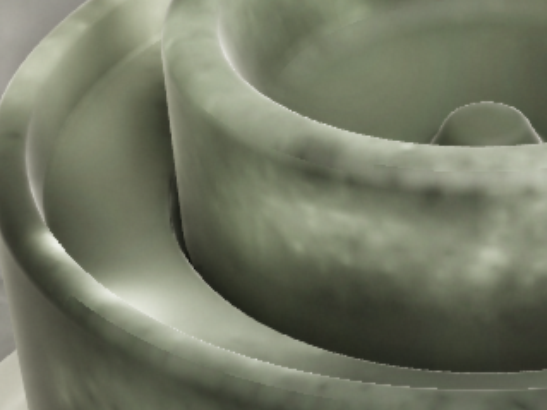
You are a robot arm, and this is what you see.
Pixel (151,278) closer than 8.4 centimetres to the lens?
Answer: no
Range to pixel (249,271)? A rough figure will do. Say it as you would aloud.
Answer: eighteen centimetres
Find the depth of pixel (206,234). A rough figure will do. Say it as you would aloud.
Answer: nineteen centimetres
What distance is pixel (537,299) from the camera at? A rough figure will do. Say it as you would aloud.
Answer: seventeen centimetres
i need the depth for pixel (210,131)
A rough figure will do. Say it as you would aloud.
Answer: eighteen centimetres
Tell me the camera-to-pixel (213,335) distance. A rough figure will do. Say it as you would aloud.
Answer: eighteen centimetres
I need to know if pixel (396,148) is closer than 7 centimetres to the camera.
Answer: no
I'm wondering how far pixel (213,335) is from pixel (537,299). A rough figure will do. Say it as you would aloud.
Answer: three centimetres
